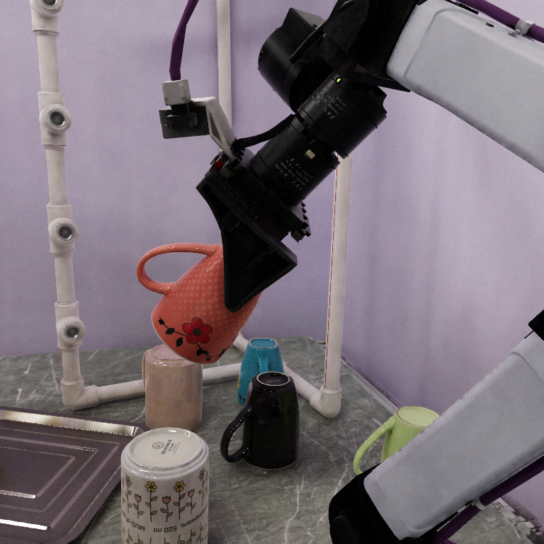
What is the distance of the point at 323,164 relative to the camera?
0.404m

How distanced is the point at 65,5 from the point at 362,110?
0.779 meters

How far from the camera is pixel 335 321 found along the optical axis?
773 mm

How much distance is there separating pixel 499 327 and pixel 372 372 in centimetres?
38.1

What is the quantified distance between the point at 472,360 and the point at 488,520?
0.237m

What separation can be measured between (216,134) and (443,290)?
0.538 m

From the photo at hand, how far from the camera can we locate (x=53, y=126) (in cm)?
66.7

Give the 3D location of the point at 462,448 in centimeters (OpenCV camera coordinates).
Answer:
(12.6, 11.6, 33.1)

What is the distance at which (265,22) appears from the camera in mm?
1019

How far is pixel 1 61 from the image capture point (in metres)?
0.901

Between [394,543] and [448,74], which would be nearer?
[448,74]

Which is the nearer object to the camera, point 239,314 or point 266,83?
point 239,314

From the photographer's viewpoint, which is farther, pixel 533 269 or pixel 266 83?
pixel 266 83

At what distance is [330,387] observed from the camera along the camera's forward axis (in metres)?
0.798

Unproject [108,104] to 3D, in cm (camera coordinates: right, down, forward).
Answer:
(-31.7, -32.4, 96.8)

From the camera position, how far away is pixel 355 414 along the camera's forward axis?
836 millimetres

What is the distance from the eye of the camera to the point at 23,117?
930 mm

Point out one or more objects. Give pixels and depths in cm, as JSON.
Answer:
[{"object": "white patterned mug", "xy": [154, 492], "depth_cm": 46.9}, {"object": "coral red mug", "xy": [184, 331], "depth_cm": 45.1}, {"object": "black mug", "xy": [268, 424], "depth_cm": 66.2}]
